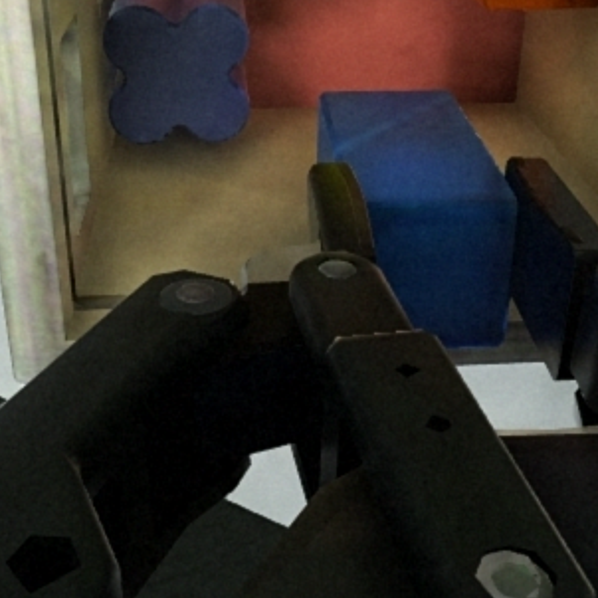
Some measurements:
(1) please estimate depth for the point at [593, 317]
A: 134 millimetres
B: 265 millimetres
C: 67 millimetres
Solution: A
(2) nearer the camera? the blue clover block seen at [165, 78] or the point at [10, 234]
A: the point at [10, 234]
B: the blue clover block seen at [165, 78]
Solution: A
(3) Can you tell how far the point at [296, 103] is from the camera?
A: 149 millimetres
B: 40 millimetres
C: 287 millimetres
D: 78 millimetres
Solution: C
